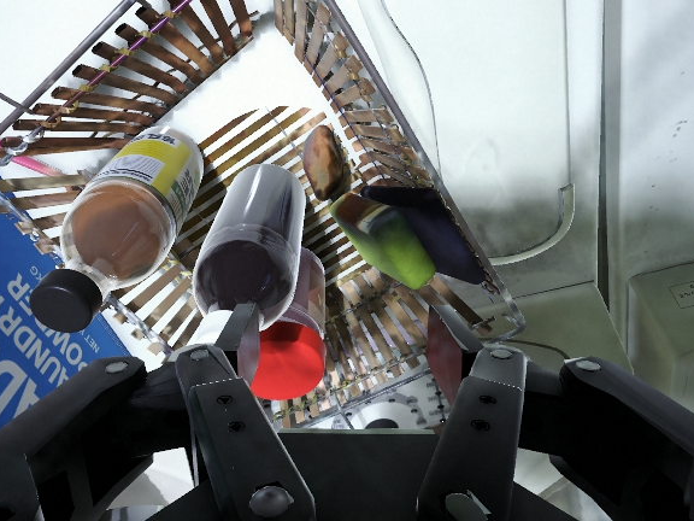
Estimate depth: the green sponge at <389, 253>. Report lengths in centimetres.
33.4 cm

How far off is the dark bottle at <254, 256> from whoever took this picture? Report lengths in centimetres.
26.5 cm

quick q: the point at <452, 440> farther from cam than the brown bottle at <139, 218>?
no

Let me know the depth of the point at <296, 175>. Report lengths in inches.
15.2 in

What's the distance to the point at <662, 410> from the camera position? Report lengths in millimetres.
92 mm

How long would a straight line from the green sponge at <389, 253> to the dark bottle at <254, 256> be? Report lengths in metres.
0.109 m

